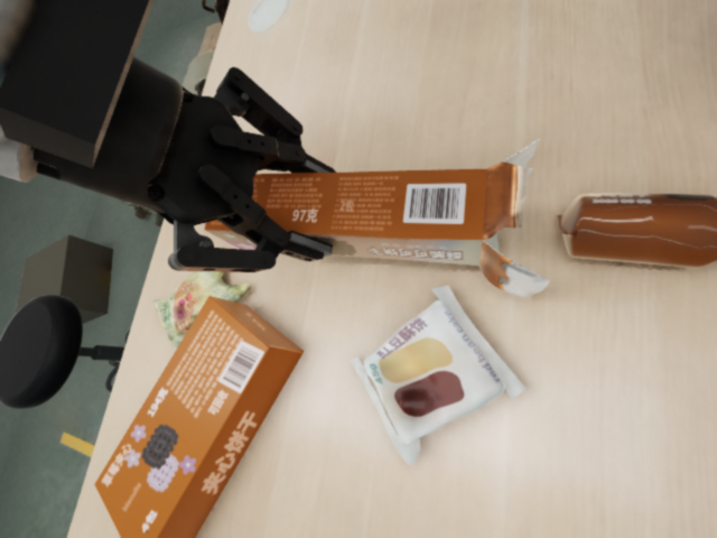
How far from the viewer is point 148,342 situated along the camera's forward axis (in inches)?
16.56

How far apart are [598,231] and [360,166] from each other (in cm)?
22.9

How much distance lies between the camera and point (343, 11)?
44.7 centimetres

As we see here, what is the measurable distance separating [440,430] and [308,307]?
163 mm

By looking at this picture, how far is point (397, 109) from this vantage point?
0.367 metres

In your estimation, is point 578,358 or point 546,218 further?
point 546,218

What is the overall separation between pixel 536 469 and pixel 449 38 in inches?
16.04

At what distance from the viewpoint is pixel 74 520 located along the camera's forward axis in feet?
1.273

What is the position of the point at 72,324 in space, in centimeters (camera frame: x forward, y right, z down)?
(94.4, -79.6, 15.4)

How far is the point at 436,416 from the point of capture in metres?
0.239

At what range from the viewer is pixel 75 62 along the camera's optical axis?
114 mm

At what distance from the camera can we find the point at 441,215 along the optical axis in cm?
21.7

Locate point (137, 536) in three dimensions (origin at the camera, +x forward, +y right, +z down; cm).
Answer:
(28.7, -18.7, 22.6)

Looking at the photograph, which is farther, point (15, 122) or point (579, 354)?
point (579, 354)

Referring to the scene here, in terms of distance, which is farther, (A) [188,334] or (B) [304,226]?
(A) [188,334]

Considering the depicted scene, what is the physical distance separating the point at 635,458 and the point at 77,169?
0.356 m

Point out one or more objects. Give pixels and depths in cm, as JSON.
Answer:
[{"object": "round disc", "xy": [258, 17], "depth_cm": 52.0}, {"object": "brown cookie packet", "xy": [639, 216], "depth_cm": 21.0}, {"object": "white packaged snack cake", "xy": [424, 393], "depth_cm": 24.6}, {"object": "closed orange box", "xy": [232, 374], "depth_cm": 29.4}, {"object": "opened box", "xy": [419, 210], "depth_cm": 22.2}]

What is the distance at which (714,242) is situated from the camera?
0.196 metres
